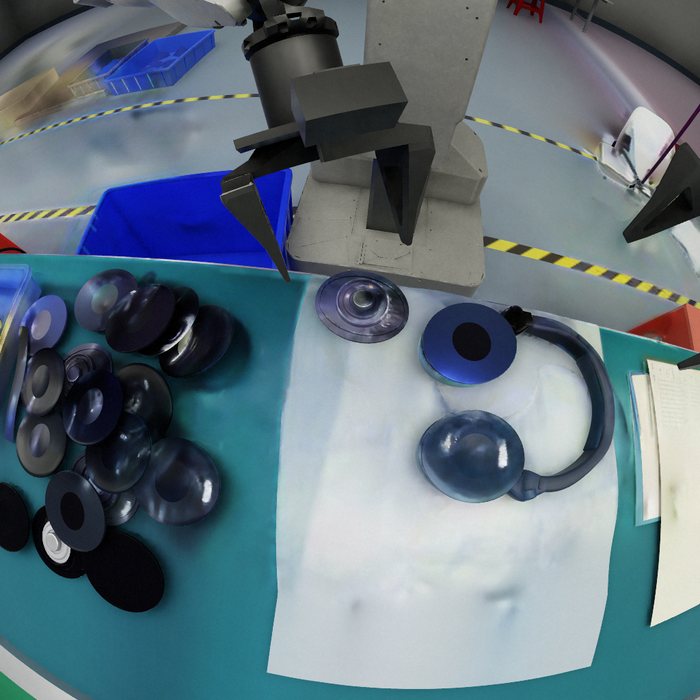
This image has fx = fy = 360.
depth from camera for the speaker plate at (89, 305)
(in inches)
11.4 inches
What's the camera's distance to the dark blue-grey headphones at (481, 458)? (in inches)
9.5 inches
distance camera point (509, 534)
(in inches)
9.5 inches
Tell me the distance between the camera and point (33, 482). (in inches)
9.4 inches
